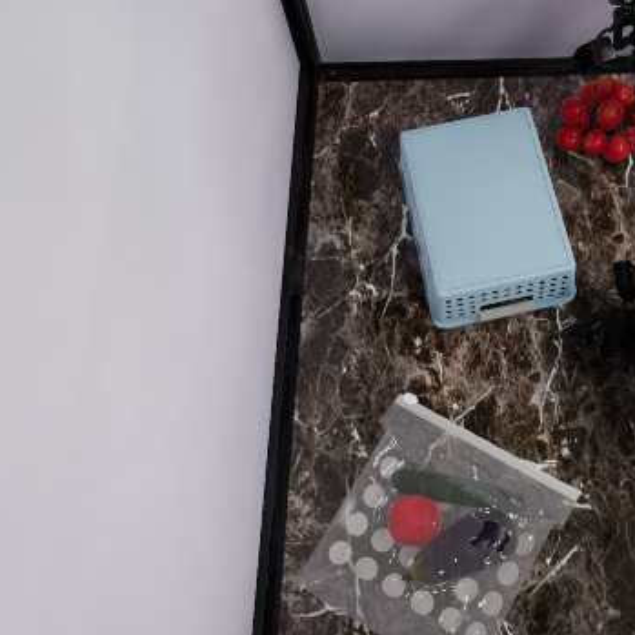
<question>How wide is the blue plastic basket?
A) 52.5 centimeters B) 33.2 centimeters C) 20.9 centimeters</question>
<answer>C</answer>
<question>How long is the blue plastic basket from one end to the other?
A) 60.6 centimeters B) 125.1 centimeters C) 29.4 centimeters</question>
<answer>C</answer>
<question>Give the depth of the blue plastic basket relative to the camera.
A) 115.4 centimeters B) 225.0 centimeters</question>
<answer>A</answer>
